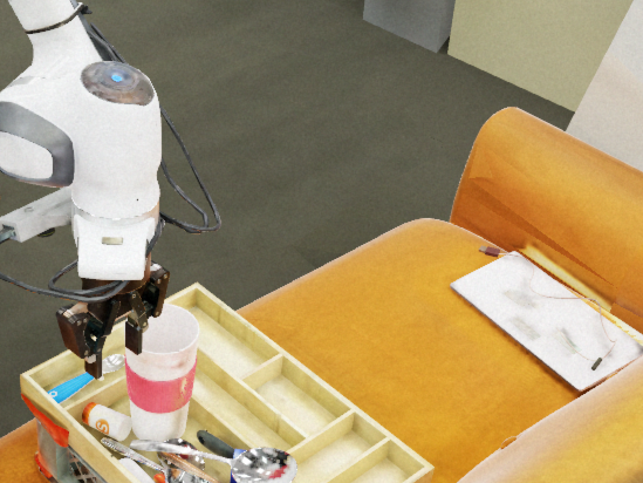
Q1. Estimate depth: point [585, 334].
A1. 1.97 m

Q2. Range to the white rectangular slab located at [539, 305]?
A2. 2.02 m

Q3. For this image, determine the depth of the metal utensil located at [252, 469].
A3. 1.47 m

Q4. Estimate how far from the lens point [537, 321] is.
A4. 2.00 m

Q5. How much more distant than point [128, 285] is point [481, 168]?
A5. 0.98 m

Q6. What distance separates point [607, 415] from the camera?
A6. 1.29 m

